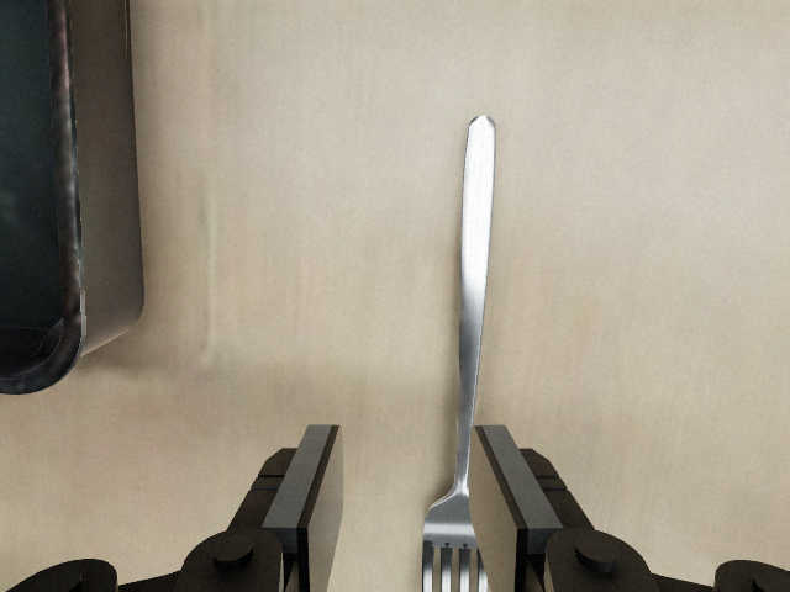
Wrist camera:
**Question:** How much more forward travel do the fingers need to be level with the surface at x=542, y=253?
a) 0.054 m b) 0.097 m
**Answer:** a) 0.054 m

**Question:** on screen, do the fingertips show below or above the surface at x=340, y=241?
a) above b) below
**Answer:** b) below

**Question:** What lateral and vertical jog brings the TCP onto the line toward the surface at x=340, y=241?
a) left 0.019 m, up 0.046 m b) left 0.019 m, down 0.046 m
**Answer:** a) left 0.019 m, up 0.046 m

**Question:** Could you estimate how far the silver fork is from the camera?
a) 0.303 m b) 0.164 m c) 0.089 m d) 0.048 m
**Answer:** b) 0.164 m

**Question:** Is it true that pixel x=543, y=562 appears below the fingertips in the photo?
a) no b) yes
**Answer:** b) yes

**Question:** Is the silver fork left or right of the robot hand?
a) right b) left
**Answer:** a) right

